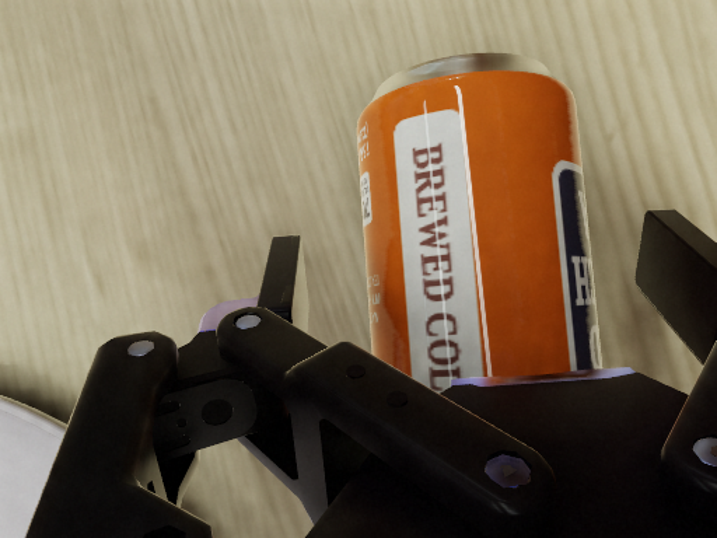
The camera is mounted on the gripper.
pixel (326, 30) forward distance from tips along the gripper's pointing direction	6.0 cm
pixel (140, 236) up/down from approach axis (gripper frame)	1.1 cm down
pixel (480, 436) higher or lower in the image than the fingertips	lower
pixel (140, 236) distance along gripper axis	2.8 cm
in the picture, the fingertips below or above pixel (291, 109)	below
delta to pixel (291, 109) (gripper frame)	4.7 cm to the left; 2.4 cm up; 4.7 cm forward
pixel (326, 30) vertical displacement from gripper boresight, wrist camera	4.6 cm up
